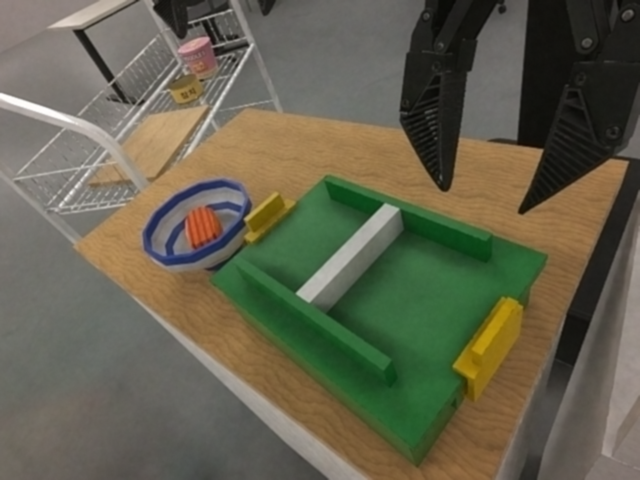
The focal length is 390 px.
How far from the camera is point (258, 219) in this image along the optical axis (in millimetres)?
349

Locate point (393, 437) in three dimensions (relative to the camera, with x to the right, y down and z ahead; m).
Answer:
(0.044, 0.118, 0.235)

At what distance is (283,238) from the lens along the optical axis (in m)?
0.343

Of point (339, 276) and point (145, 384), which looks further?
point (145, 384)

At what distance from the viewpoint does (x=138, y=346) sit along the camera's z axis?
1625 mm

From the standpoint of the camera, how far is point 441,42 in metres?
0.200

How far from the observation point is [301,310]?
10.05 inches

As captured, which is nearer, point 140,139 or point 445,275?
point 445,275

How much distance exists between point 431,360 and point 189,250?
294mm

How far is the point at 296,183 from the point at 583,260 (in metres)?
0.316

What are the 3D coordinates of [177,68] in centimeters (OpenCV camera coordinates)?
(-41.9, -50.4, 115.8)

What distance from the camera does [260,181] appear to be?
52.7cm

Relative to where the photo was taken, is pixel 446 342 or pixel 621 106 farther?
pixel 446 342

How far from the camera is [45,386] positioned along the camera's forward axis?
1.619 m

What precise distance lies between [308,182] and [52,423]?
5.231ft

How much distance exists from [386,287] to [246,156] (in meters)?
0.377

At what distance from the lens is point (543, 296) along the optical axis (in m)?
0.305
